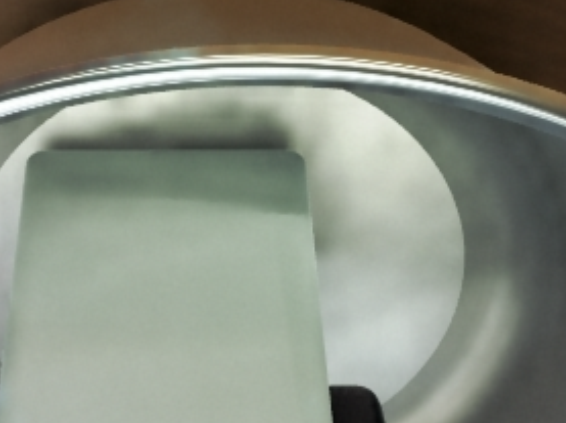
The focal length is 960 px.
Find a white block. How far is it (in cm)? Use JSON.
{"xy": [215, 407], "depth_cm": 8.5}
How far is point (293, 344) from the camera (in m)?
0.09
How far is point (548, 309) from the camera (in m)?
0.13
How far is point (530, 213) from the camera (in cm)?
12.7
